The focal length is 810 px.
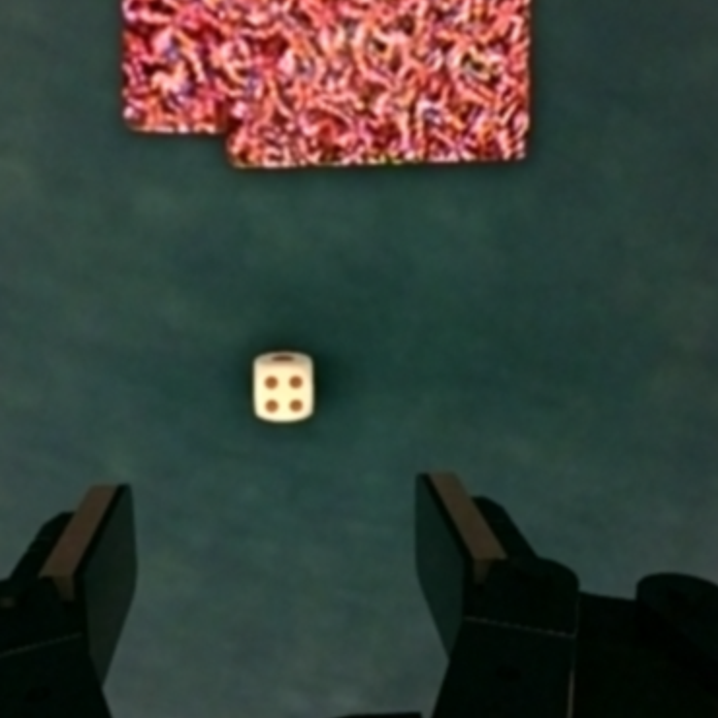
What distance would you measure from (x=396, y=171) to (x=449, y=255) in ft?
0.098

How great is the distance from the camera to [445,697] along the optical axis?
0.267ft

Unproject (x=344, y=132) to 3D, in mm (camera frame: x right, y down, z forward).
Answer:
(-5, -65, 230)

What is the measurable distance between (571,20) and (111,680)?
25.3cm

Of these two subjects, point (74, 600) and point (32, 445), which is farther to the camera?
point (32, 445)

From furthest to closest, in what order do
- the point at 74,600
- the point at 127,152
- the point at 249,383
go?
the point at 249,383
the point at 127,152
the point at 74,600

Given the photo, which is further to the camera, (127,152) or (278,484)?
(278,484)

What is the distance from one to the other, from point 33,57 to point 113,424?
0.111 meters

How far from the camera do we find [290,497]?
0.261 meters

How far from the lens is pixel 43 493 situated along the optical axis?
0.827ft

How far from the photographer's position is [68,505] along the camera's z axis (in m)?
0.254

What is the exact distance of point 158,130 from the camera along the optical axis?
0.228m

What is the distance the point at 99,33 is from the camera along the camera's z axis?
22.0cm

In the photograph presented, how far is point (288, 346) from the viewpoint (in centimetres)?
24.8

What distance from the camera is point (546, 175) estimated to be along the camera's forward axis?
0.799 ft

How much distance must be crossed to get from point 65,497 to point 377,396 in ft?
0.342

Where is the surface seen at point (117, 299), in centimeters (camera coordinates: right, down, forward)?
(-7.3, -1.8, 23.9)
